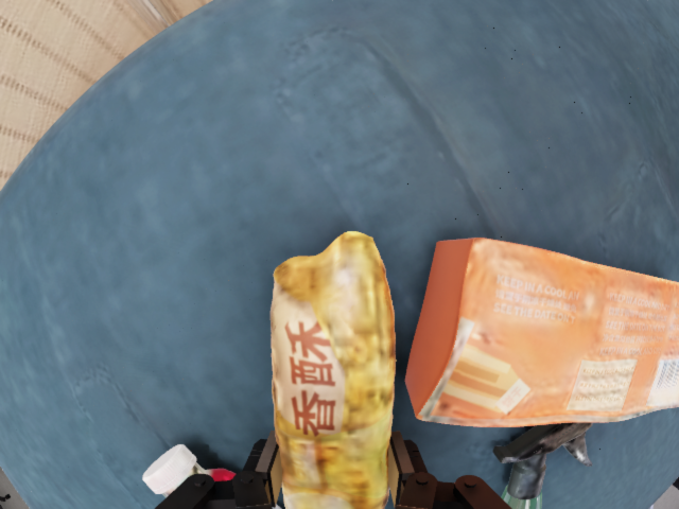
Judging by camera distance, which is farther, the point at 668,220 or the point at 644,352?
the point at 668,220

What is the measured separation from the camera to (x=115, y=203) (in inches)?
6.99

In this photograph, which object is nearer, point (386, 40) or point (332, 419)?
point (332, 419)

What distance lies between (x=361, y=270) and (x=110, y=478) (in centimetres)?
29.0

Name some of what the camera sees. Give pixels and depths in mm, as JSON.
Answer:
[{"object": "yellow gold snack pack", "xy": [351, 402], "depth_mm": 122}, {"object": "orange box", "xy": [490, 358], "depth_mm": 124}]

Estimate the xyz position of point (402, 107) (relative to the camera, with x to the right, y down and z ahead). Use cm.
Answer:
(3.7, -8.7, 17.4)

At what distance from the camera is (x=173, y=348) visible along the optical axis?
7.05 inches

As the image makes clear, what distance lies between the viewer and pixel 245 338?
178 millimetres

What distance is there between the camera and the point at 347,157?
0.574 ft

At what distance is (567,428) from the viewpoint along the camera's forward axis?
15.5 centimetres

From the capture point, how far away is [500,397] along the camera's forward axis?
4.88 inches

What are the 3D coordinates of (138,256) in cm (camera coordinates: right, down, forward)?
(-12.9, 0.1, 17.8)

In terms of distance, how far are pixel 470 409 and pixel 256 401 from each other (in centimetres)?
12.4

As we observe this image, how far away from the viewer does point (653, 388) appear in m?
0.123

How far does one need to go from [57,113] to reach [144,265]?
0.417 m

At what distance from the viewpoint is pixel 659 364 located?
0.122 m

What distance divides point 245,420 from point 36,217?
0.232m
